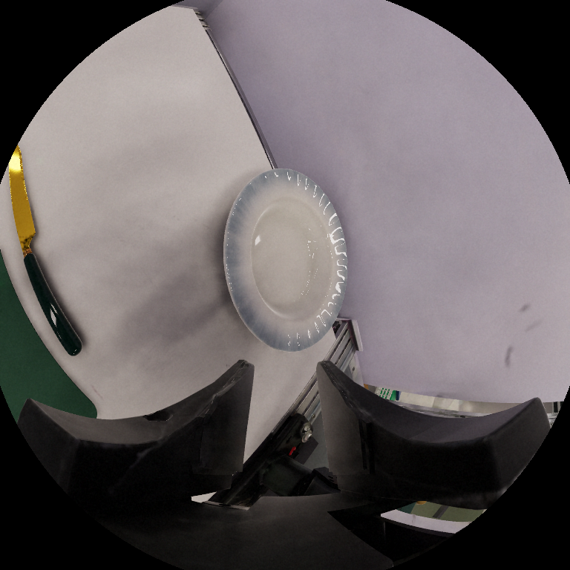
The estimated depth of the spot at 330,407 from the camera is 9 centimetres.
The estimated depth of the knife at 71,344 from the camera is 9 centimetres.
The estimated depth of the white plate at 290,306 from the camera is 26 centimetres.
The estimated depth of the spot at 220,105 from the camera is 18 centimetres.
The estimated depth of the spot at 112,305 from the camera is 12 centimetres.
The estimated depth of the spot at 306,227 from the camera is 28 centimetres.
